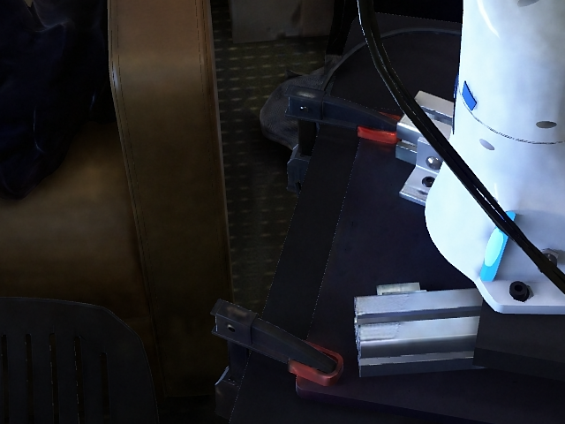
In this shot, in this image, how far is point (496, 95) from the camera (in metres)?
0.87

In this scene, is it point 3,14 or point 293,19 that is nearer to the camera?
point 3,14

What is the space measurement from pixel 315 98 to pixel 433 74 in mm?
137

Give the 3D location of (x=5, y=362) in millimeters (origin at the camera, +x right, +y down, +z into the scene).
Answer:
(-348, 189, 1668)

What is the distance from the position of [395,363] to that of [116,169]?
0.66m

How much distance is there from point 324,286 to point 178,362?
67.5 cm

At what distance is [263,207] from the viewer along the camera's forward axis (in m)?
2.12

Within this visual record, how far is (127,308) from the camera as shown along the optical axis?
1607mm

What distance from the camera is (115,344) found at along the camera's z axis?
4.494 feet

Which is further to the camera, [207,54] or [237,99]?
[237,99]

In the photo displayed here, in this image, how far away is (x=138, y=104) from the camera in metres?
1.35

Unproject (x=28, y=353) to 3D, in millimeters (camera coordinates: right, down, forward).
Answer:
(-317, 177, 1658)

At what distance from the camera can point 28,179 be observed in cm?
149.5

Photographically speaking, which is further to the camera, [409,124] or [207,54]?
[207,54]

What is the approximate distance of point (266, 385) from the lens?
101.7 centimetres

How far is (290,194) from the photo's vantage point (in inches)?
84.00

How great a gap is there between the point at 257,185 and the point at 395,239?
3.512ft
